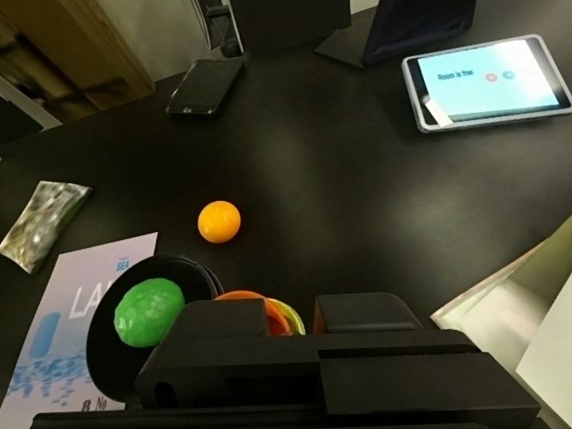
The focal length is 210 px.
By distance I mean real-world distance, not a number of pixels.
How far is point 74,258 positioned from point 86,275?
0.058 m

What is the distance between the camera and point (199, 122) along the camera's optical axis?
1.901ft

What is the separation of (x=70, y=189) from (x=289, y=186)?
22.17 inches

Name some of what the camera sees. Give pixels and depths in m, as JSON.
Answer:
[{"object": "tablet", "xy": [509, 71], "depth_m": 0.415}, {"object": "flat packet", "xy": [38, 241], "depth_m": 0.431}, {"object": "orange ball", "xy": [211, 219], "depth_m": 0.349}, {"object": "black flat case", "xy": [218, 78], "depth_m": 0.632}, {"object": "dark flat triangular slab", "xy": [331, 46], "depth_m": 0.643}]

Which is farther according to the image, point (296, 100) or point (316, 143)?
point (296, 100)

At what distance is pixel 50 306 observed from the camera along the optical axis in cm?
37.7

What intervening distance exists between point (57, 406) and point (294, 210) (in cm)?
47.7

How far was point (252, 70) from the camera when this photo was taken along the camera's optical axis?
0.663 metres

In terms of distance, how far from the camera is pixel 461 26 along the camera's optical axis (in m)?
0.567

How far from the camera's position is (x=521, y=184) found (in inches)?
14.19

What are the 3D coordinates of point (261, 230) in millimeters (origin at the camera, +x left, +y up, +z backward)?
(48, -30, -393)

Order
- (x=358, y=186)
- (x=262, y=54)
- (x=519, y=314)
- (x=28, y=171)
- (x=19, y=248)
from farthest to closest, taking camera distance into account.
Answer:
(x=262, y=54) > (x=28, y=171) > (x=19, y=248) > (x=358, y=186) > (x=519, y=314)

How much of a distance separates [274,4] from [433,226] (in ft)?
3.198

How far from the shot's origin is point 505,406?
0.096ft

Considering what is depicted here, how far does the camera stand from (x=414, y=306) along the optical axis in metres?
0.303

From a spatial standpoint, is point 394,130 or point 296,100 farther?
point 296,100

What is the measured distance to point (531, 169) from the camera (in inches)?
14.57

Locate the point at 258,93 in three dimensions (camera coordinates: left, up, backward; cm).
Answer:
(8.4, 36.3, -60.0)
